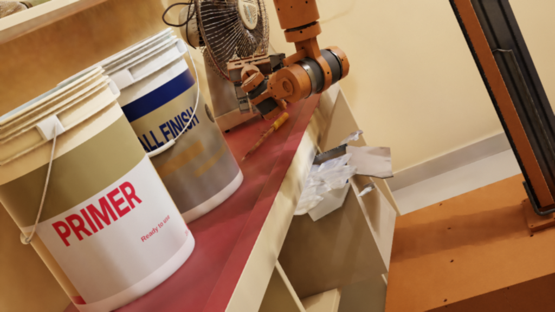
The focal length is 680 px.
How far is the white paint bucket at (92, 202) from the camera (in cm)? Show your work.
Physical size ≈ 41.1 cm
Edge pixels: (35, 97), (136, 298)
Size in pixels = sqrt((136 - 35)^2 + (298 - 97)^2) = 225 px
Distance = focal length * physical size / size in pixels = 680 * 41.1 / 225 = 124.2 cm
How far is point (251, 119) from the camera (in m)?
2.23
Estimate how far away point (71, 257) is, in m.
1.24
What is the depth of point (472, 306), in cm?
166.3
